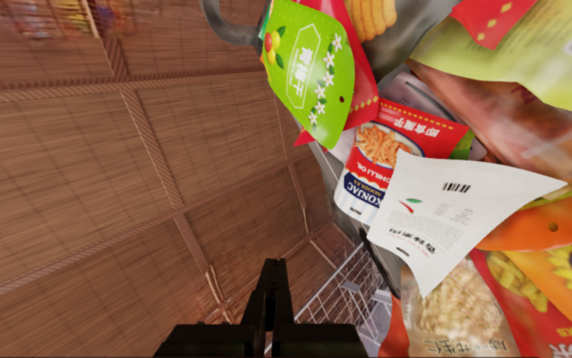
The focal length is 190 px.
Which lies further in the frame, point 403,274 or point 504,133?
point 403,274

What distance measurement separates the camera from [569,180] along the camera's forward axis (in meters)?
0.17

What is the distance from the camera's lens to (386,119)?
24.4 cm

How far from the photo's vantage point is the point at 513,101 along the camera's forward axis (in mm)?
178

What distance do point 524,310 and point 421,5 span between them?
0.35 metres

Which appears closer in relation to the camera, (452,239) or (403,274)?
(452,239)

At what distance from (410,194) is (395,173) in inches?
1.30

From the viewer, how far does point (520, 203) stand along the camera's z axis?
0.19 metres

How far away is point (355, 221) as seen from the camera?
1.392 ft

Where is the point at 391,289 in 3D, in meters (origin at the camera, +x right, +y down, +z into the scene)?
(0.230, 0.239, 0.424)

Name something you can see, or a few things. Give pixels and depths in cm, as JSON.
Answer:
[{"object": "metal trolley", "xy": [211, 11], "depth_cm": 32.5}, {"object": "white wire rack", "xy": [381, 318], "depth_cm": 96.5}, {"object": "green plum packet", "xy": [290, 51], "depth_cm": 25.0}]

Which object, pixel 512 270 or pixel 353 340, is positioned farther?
pixel 512 270

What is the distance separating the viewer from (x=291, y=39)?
0.797 ft

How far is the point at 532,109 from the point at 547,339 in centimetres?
23.9

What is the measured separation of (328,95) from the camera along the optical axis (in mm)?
241

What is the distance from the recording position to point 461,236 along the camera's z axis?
0.25 meters

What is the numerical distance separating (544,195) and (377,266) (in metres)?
0.31

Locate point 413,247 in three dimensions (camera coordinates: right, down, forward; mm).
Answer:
(217, 116, 331)
